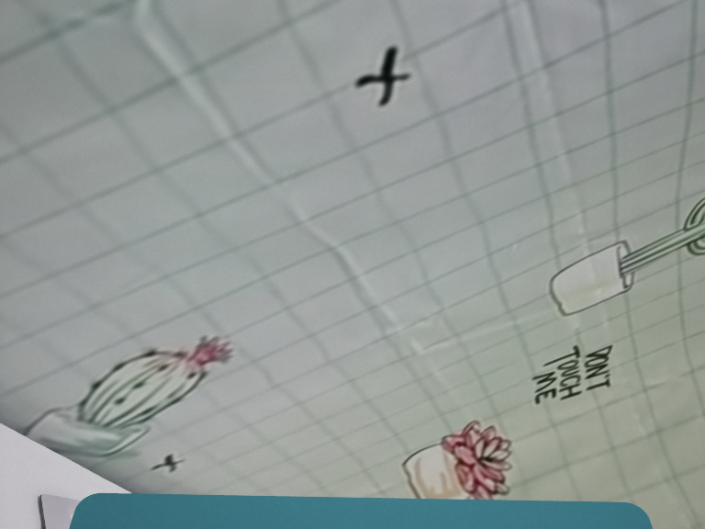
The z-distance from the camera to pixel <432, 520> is 13cm.
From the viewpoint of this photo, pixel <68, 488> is 47cm away.
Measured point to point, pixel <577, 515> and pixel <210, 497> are 6cm apart.
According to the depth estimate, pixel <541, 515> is 13cm from the camera.
